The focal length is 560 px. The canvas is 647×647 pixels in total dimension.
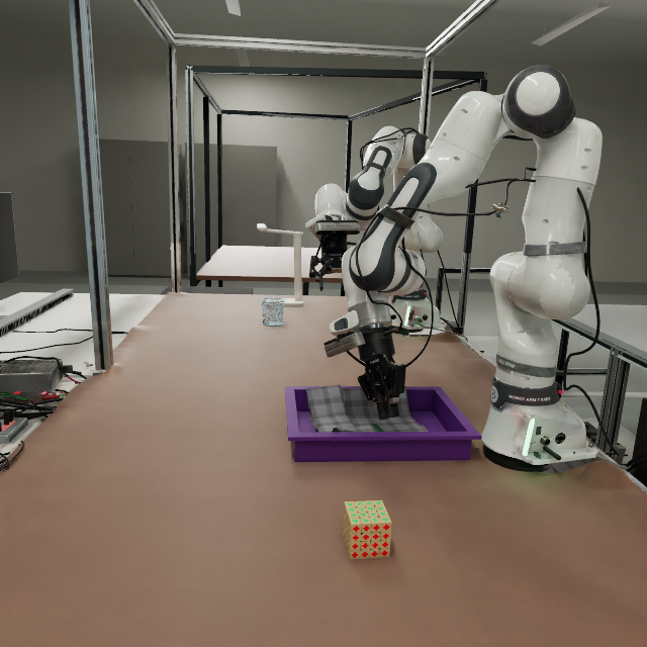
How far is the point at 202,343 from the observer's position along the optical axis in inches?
75.27

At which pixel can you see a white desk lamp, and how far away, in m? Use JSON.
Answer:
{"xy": [298, 283], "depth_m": 2.558}

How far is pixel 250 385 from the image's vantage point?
1.520 meters

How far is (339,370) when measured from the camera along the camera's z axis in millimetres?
1675

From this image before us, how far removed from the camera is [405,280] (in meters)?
1.095

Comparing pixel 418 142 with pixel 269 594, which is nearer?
pixel 269 594

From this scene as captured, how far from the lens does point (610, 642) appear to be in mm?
683

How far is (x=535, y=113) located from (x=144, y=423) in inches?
39.50

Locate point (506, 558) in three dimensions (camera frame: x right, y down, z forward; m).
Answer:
(0.273, 0.349, 0.834)

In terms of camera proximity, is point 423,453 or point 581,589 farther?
point 423,453

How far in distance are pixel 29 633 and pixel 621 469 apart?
1.028m

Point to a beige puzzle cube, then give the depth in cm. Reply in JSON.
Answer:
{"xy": [373, 525], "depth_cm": 81.0}

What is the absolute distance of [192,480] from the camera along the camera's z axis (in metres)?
1.022

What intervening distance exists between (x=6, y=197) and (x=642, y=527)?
238.7 centimetres

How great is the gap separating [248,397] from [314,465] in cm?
39.1

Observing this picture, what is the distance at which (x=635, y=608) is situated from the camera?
2.435 ft

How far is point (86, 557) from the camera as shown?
2.635 feet

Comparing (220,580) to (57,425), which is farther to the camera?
(57,425)

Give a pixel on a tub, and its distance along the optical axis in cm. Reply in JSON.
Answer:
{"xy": [451, 442], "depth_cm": 112.3}

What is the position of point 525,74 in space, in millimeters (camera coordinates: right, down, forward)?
(337, -417, 938)
